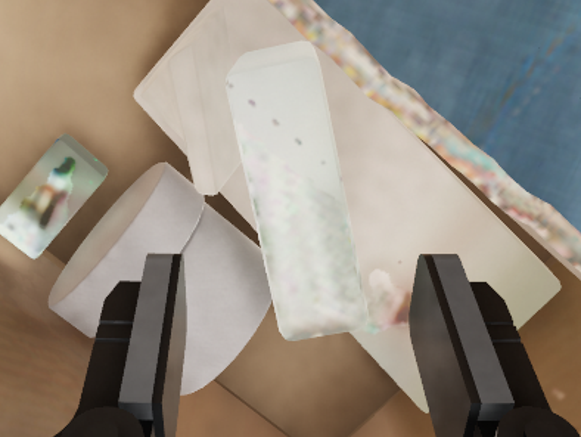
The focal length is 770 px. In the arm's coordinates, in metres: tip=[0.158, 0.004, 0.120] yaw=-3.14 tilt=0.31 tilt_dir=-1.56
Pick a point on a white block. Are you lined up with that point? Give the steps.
White block: pixel (288, 124)
Where the gripper would land: (291, 241)
Offset right in the image ~ -0.002 m
Offset up in the image ~ 0.028 m
Image right, in the arm's axes = (cos(yaw), sin(yaw)) = (cos(-3.14), sin(-3.14)) = (-1.000, -0.002)
Image up, in the arm's axes = (-sin(yaw), cos(yaw)) = (0.002, -1.000)
Move = offset right * image right + offset up * image up = -0.002 * (-1.000, -0.002) + 0.028 * (0.002, -1.000) = (0.002, -0.028) m
Goal = tip + move = (0.158, 0.004) + (0.002, -0.028) = (0.160, -0.024) m
Length of the move = sqrt(0.002**2 + (-0.028)**2) = 0.028 m
Lined up (within 0.02 m)? 0.028 >= 0.02, so no
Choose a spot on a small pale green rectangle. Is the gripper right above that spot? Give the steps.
Small pale green rectangle: pixel (68, 189)
Where the gripper would land: (291, 241)
Offset right in the image ~ -0.067 m
Offset up in the image ~ -0.007 m (measured in the arm's xy plane; from this camera angle, the point appears above the landing spot)
Image right, in the arm's axes = (cos(yaw), sin(yaw)) = (cos(-3.14), sin(-3.14)) = (-1.000, -0.002)
Image up, in the arm's axes = (-sin(yaw), cos(yaw)) = (0.002, -1.000)
Move = offset right * image right + offset up * image up = -0.067 * (-1.000, -0.002) + (-0.007) * (0.002, -1.000) = (0.067, 0.007) m
Goal = tip + move = (0.158, 0.004) + (0.067, 0.007) = (0.225, 0.011) m
Length of the move = sqrt(0.067**2 + 0.007**2) = 0.067 m
Lined up (within 0.02 m)? 0.067 >= 0.02, so no
